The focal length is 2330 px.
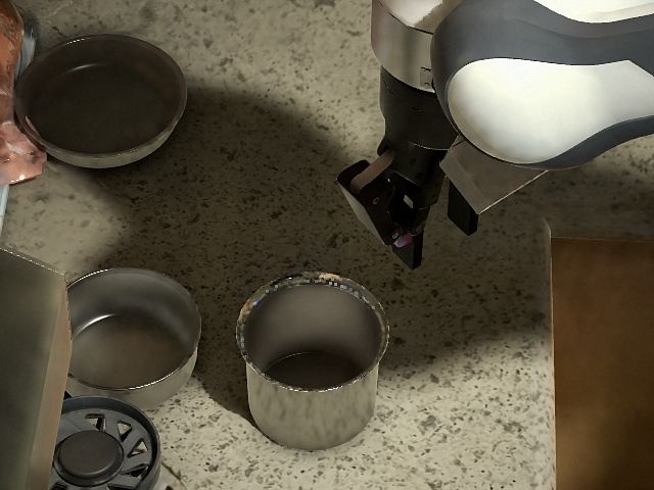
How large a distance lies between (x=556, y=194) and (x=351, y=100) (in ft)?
0.605

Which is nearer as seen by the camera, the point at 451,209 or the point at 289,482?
the point at 451,209

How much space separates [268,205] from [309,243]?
0.049m

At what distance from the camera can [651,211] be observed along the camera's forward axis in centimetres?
176.6

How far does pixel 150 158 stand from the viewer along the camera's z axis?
1797 mm

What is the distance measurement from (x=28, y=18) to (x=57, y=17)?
0.027 m

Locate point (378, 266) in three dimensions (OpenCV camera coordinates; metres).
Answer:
(0.038, 0.016, 1.728)

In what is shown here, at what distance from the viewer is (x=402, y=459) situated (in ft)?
5.299

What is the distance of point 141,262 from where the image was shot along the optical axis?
172.9cm

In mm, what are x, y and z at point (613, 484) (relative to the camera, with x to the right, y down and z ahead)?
(254, 212, 2061)

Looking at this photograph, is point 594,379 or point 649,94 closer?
point 649,94

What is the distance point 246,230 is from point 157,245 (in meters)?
0.068

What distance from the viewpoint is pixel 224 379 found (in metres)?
1.659

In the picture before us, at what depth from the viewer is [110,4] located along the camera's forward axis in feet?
6.259

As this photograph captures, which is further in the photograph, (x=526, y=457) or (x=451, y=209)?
(x=526, y=457)

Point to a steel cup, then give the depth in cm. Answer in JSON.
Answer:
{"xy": [332, 355], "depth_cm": 167.2}

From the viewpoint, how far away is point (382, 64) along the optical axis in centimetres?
130.1

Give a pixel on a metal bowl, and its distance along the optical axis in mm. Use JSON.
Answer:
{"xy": [88, 117], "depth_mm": 1822}

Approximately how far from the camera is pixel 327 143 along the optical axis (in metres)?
1.809
